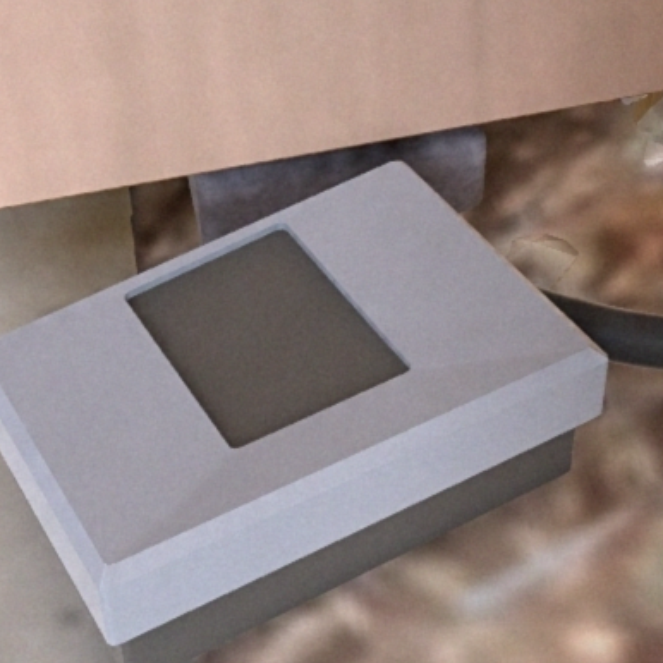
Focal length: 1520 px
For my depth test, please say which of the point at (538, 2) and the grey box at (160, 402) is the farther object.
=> the point at (538, 2)
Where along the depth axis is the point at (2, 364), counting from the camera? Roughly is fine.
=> 0.34 metres
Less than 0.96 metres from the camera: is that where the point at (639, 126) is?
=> yes
